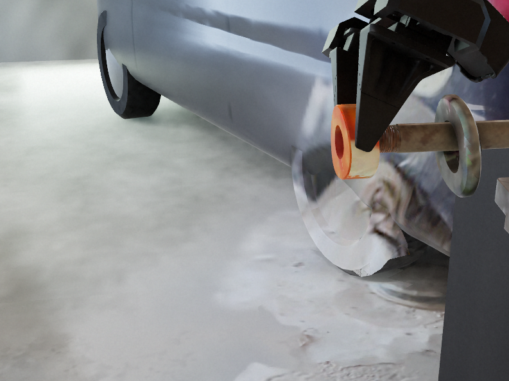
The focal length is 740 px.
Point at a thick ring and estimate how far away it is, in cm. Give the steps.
Location: (460, 177)
Edge pixels: (457, 95), (457, 196)
Span in pixels = 196 - 95 = 101 px
Real span ~ 7.0 cm
Depth = focal length * real span / span in pixels = 740 * 7.0 / 101 = 51.3 cm
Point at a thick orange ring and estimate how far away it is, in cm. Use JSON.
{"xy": [357, 165], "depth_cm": 49.2}
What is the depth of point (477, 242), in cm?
89.3
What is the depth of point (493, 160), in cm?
84.1
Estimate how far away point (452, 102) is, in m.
0.508
